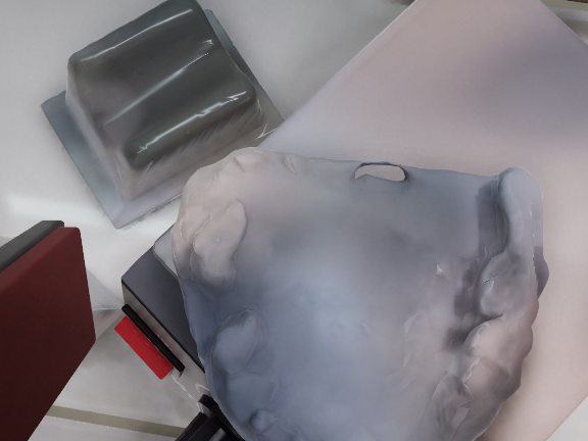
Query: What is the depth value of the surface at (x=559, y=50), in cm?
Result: 12.4
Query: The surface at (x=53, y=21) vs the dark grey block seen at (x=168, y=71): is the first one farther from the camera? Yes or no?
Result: yes
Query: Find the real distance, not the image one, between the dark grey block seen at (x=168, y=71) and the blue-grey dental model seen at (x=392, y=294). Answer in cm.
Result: 12.0
